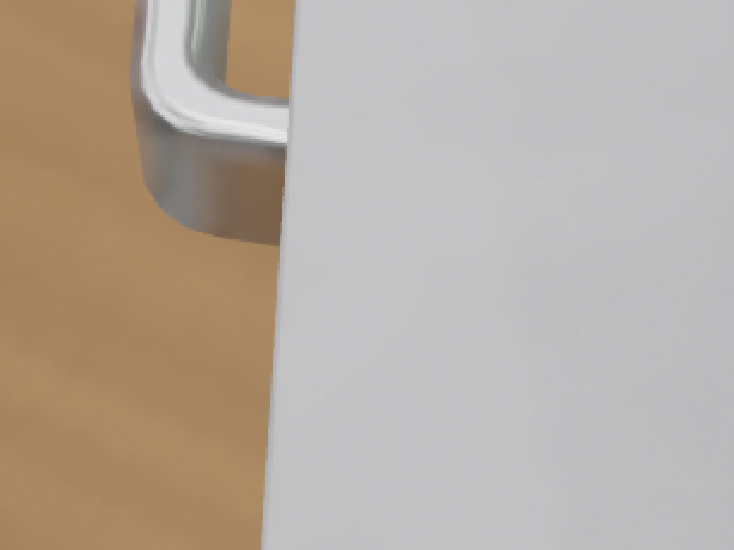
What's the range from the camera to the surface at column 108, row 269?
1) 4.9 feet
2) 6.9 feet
1
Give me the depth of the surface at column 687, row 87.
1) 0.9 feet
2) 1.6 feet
2
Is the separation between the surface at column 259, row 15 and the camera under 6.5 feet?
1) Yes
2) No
1
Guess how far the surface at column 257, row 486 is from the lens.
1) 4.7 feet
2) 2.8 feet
1
